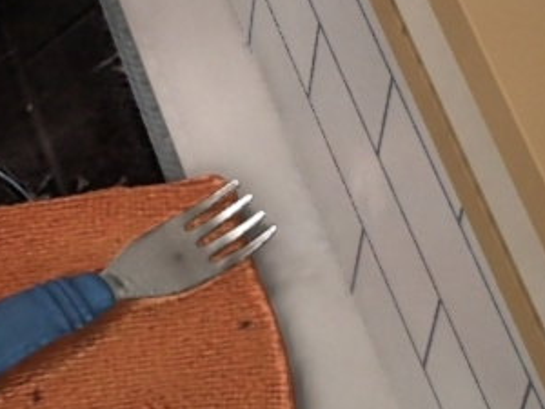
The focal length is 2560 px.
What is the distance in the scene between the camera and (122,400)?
2.443ft

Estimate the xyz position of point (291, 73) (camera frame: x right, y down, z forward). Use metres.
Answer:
(0.006, -0.041, 0.796)

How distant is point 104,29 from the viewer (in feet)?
2.73

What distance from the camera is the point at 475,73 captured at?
0.30 meters

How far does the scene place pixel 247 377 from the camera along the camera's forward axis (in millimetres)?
753

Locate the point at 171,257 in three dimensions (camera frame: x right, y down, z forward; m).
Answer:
(-0.030, 0.016, 0.774)

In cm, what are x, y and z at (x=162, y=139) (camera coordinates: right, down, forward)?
(-3.5, -2.1, 80.8)

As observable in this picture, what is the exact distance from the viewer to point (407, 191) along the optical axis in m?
0.71

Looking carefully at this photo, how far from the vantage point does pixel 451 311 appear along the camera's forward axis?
69.5cm

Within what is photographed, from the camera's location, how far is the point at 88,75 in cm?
82.0

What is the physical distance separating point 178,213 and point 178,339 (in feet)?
0.14

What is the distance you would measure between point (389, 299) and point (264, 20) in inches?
4.43

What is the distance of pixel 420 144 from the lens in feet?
2.25

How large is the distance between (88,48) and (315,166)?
88mm

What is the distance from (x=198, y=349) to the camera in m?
0.76
